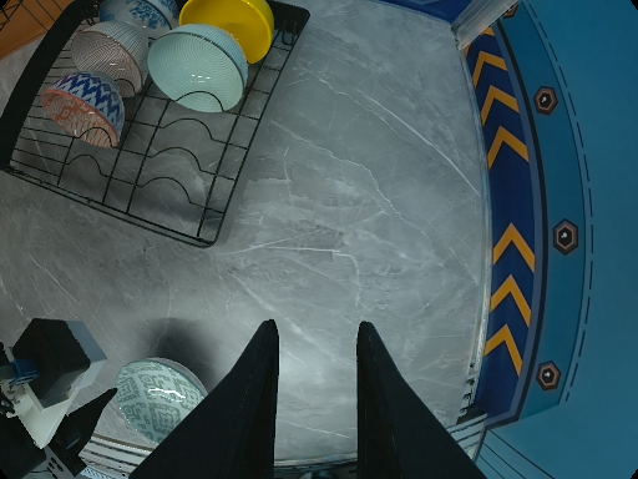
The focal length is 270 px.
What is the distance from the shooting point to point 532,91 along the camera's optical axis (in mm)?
273

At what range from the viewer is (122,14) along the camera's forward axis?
0.198 meters

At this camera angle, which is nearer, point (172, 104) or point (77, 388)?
point (77, 388)

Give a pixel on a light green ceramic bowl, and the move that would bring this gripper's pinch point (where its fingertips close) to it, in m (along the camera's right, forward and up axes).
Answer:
(224, 75), offset (-0.106, 0.150, 0.222)

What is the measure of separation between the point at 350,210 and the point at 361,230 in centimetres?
2.6

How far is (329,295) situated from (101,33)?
1.246 ft

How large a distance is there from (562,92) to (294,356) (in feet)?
1.627

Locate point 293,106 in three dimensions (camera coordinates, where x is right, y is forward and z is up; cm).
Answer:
(-3.1, 29.6, 15.9)

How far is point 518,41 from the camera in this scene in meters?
0.267

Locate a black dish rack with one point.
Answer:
(293,15)

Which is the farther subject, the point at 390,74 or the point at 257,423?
the point at 390,74

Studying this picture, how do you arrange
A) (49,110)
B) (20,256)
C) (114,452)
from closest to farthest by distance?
1. (49,110)
2. (20,256)
3. (114,452)

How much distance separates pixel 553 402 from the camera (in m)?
0.225

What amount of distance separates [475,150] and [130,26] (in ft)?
1.557

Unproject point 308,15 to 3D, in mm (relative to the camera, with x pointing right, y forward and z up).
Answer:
(-12, 228, 248)

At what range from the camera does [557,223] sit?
26.4cm

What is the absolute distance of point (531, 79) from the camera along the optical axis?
268 mm

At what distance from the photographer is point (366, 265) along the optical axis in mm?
310

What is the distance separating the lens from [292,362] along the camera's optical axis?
29.5 centimetres
